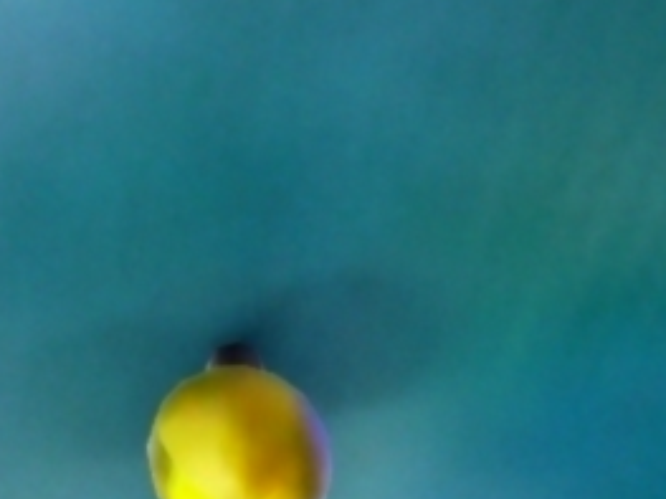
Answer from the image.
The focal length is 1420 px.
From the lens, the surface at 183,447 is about 15.0 centimetres away.
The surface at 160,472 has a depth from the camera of 15.3 centimetres.
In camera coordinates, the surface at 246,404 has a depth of 15.2 centimetres.
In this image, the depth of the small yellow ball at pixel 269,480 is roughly 14.9 centimetres.
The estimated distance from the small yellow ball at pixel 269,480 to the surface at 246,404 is 0.9 centimetres.
